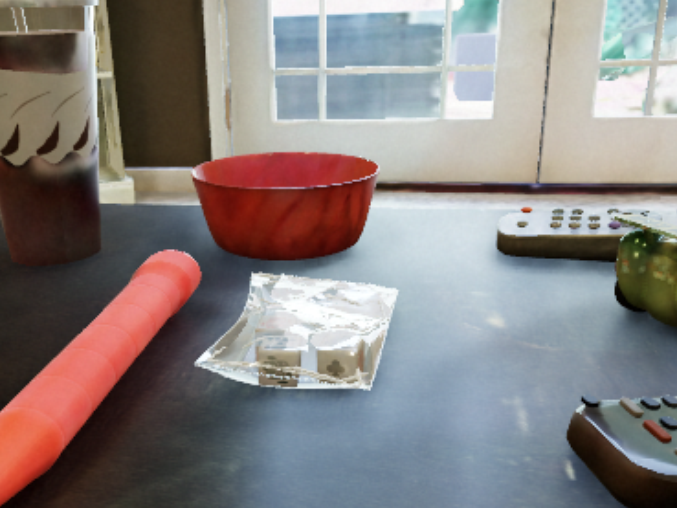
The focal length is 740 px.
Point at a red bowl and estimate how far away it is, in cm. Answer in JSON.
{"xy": [321, 209], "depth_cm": 42.3}
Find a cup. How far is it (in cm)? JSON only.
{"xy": [15, 87], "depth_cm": 41.2}
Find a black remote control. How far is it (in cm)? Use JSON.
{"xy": [644, 474], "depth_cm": 20.9}
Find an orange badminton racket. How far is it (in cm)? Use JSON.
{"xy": [77, 367], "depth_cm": 26.9}
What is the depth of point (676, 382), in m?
0.294
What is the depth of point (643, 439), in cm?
22.5
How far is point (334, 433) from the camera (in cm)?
26.8
